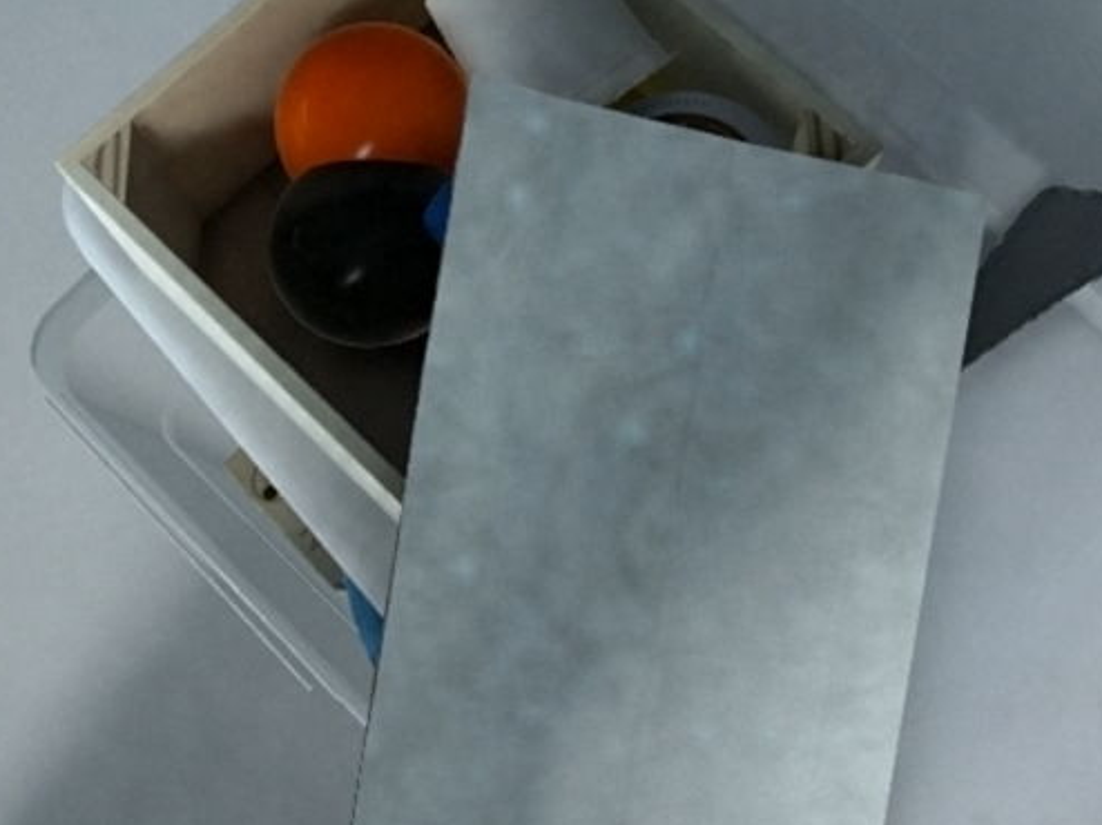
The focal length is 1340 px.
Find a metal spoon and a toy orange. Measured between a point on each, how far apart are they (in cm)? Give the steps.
Metal spoon: at (1076, 250), depth ≈ 32.8 cm
Toy orange: at (342, 90), depth ≈ 31.1 cm
Offset across the image ≈ 18.1 cm
Depth offset = 32.8 − 31.1 = 1.7 cm
Straight-line distance = √(offset across the image² + depth offset²) = √(18.1² + 1.7²) = 18.2 cm
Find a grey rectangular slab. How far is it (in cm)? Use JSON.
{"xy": [790, 324], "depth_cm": 27.7}
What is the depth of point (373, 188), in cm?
30.8
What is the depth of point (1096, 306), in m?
0.33
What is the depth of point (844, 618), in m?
0.28
